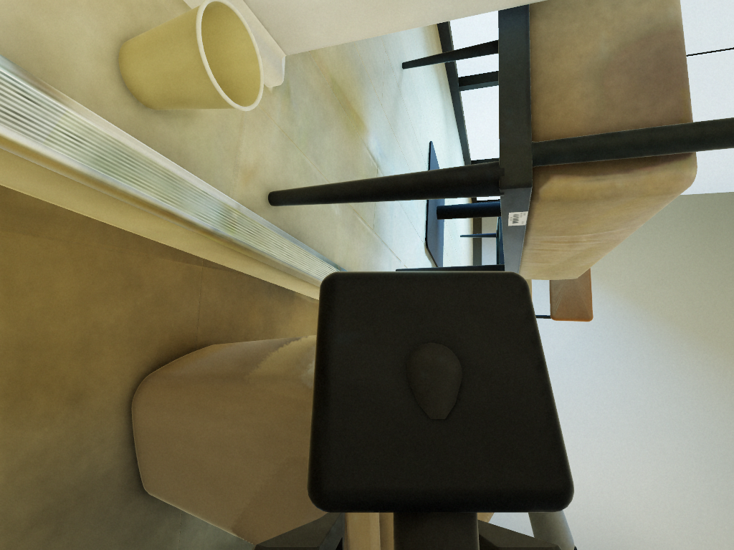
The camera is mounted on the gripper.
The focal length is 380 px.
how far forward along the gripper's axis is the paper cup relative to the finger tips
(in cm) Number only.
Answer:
6.5
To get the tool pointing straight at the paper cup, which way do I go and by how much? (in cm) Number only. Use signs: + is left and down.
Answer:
(+11.8, -24.2)
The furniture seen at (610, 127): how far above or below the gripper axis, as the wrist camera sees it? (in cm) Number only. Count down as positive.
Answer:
-25.0
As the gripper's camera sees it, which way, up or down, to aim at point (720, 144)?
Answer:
up
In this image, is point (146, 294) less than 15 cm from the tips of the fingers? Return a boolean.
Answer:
False
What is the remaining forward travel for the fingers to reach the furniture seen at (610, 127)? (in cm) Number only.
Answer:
16.3
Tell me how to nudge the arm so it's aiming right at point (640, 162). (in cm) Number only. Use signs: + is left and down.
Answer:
(-22.6, -21.4)
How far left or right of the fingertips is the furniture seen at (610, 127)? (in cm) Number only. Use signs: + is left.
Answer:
-20.8
